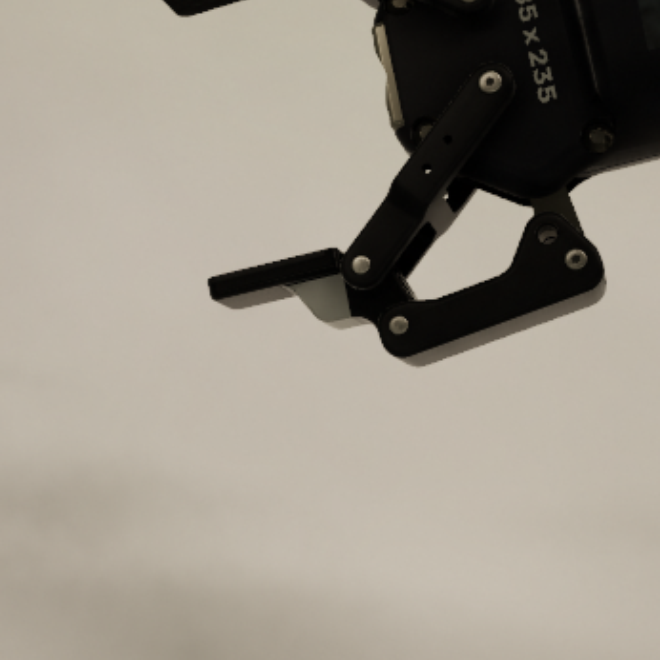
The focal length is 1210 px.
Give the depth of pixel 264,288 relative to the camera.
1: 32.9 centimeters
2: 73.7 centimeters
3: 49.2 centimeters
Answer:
1
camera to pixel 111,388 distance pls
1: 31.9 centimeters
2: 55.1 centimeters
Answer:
2
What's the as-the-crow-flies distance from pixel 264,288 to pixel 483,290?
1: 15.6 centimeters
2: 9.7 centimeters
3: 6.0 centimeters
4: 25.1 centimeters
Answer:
3
